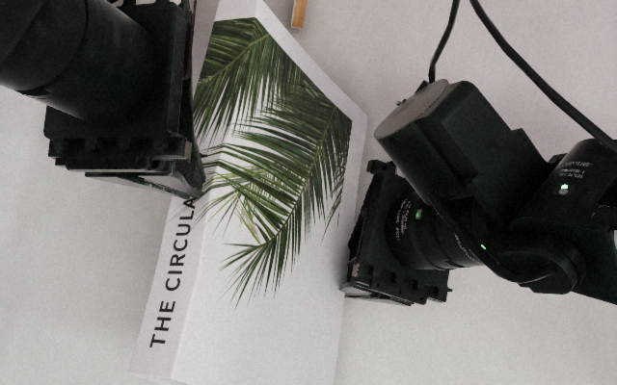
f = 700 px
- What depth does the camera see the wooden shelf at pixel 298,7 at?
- 669 mm
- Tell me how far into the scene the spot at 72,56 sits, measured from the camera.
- 298 mm
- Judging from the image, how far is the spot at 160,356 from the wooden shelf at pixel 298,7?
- 388 mm
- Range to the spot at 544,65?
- 730 mm
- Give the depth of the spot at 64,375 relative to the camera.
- 535 mm
